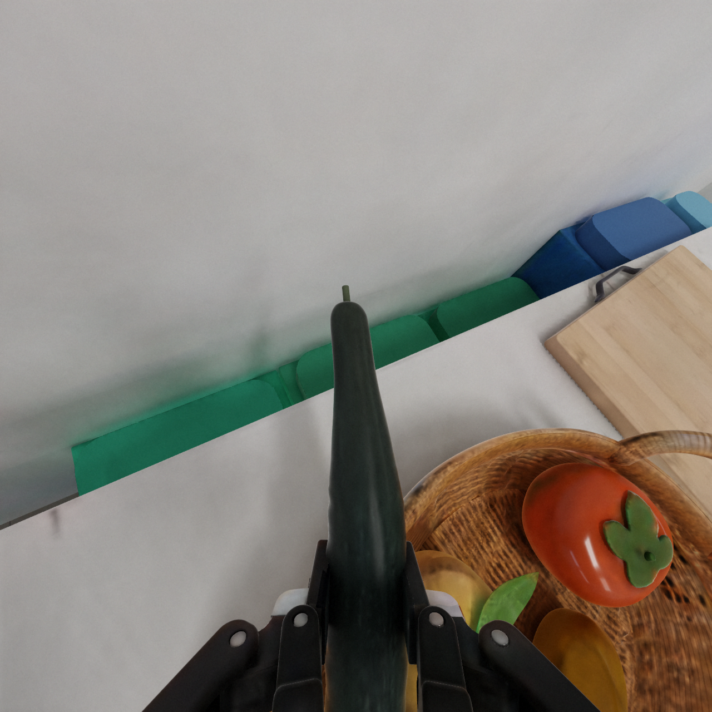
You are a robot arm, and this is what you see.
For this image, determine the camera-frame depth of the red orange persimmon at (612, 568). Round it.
18 cm
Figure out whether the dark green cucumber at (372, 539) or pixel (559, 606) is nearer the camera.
the dark green cucumber at (372, 539)
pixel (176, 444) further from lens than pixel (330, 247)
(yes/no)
yes
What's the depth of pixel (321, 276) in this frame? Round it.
35 cm
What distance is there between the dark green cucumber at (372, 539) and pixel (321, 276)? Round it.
29 cm
